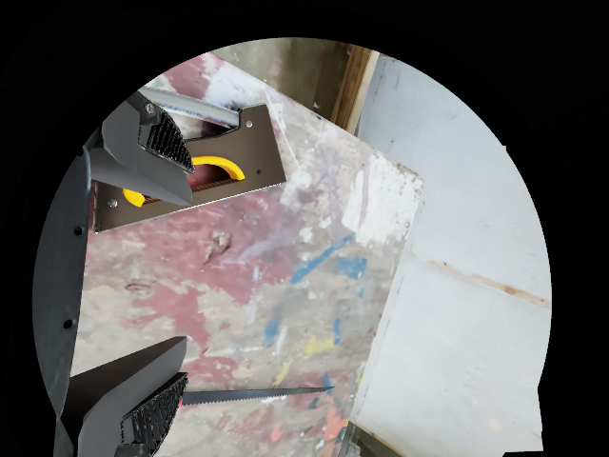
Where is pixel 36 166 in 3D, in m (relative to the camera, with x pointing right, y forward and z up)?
(-0.013, 0.013, 0.003)

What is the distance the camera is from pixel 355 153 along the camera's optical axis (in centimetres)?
35.7

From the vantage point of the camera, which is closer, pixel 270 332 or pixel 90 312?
pixel 90 312

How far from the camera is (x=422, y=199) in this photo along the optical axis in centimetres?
89.9

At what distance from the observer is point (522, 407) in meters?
0.77

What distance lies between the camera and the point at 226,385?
32.1 centimetres

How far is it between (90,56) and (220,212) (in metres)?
0.28

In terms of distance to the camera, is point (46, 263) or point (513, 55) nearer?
point (513, 55)

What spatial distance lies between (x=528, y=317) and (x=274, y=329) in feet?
2.72

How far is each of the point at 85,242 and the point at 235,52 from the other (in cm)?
78.6

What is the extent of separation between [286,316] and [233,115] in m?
0.24

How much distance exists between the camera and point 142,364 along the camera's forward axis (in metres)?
0.12

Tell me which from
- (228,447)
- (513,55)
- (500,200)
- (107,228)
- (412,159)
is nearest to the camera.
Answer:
(513,55)

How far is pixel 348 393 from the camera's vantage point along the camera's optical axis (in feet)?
1.46

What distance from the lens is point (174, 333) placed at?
0.28 meters

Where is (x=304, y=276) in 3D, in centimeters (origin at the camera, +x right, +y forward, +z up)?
(-0.1, 35.1, -6.1)

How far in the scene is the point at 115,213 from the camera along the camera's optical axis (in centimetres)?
21.2
